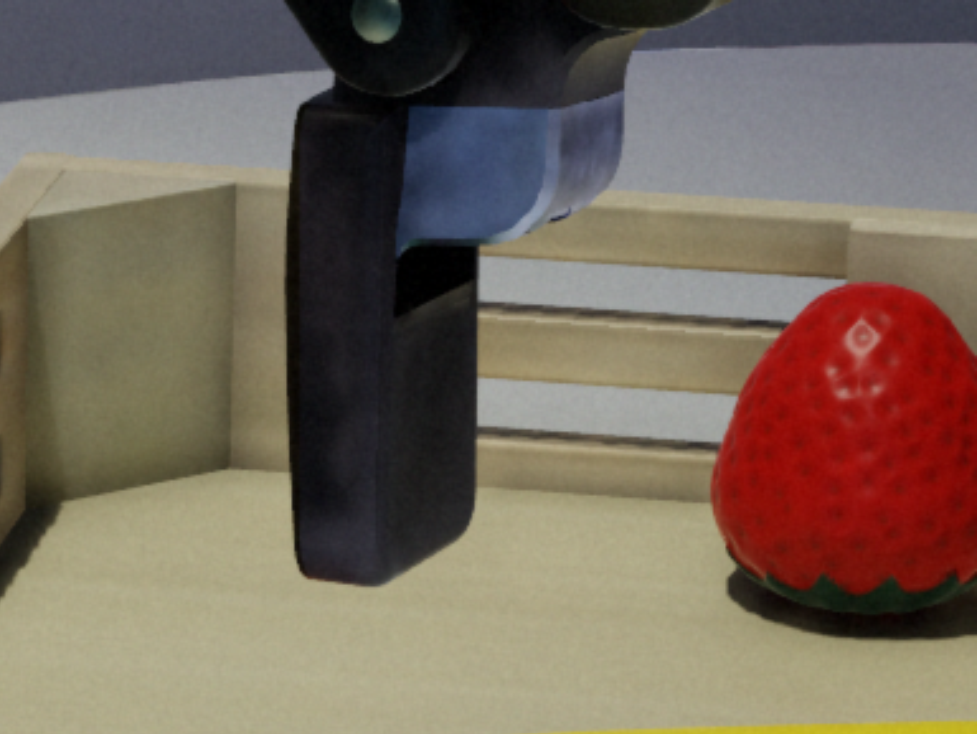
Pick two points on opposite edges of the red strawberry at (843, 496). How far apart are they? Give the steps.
True span ≈ 4.8 cm
Edge pixels: (843, 284), (843, 612)
Span in pixels = 612 - 284 = 328 px
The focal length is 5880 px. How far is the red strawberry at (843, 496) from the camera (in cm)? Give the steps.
Depth = focal length * true span / span in pixels = 5880 * 4.8 / 328 = 86.0 cm
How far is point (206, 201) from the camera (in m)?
0.924
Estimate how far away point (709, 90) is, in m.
1.202
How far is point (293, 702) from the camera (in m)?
0.837
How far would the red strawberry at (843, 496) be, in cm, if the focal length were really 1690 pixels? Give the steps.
Depth = focal length * true span / span in pixels = 1690 * 4.8 / 328 = 24.7 cm
